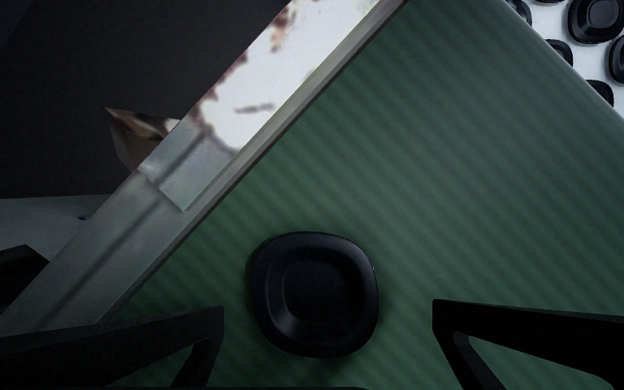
Need to know if the spot at column 617, row 106 is further from the camera than the spot at column 355, row 246. Write 1 for yes and 0 for no. -> 1
Need to know the nearer one: the spot at column 478, row 389 or the spot at column 314, row 255. -> spot at column 478, row 389
The black rounded disc at column 323, row 319 closer than 2 inches to the lens? Write 1 for yes and 0 for no. -> 0
Distance of the spot at column 585, row 56 from the lens, in inches? Just the number. -> 12.0
I'd like the distance from the camera to the spot at column 276, row 322. Answer in inches. Just the number. -> 4.5
Estimate the distance from the camera to the spot at column 469, row 353. Answer in inches. Just the number. -> 3.2
